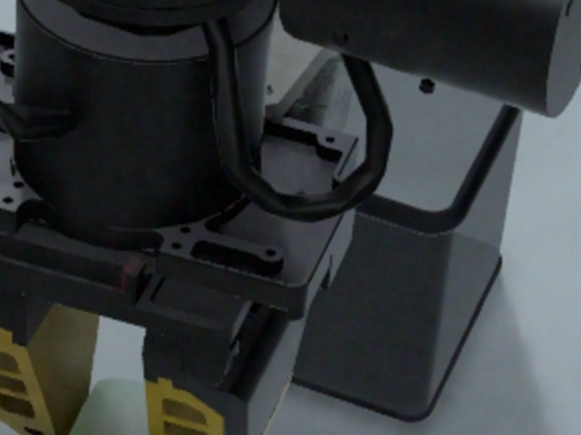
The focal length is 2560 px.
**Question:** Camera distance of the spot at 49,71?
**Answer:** 554 mm

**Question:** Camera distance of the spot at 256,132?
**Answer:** 577 mm

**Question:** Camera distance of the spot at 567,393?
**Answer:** 799 mm

